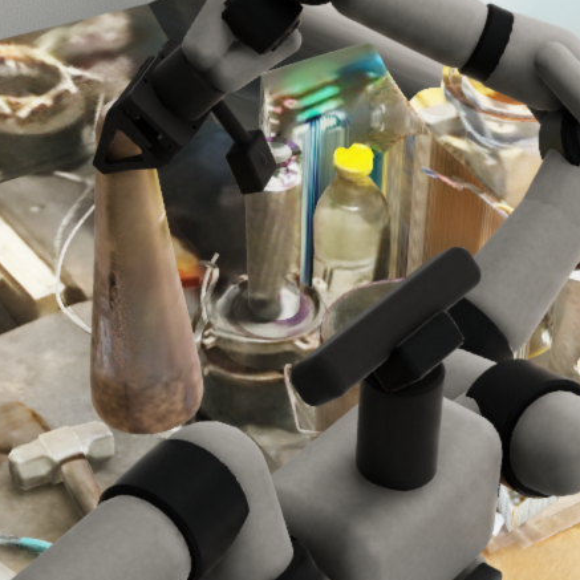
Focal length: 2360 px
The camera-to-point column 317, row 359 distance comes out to 1.59 metres.
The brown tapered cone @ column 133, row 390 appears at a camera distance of 2.16 metres.
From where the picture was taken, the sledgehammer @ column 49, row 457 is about 2.32 metres away.
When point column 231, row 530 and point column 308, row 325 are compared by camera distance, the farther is point column 308, row 325.
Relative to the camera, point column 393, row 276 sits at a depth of 2.51 metres.
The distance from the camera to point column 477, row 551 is 1.80 metres.
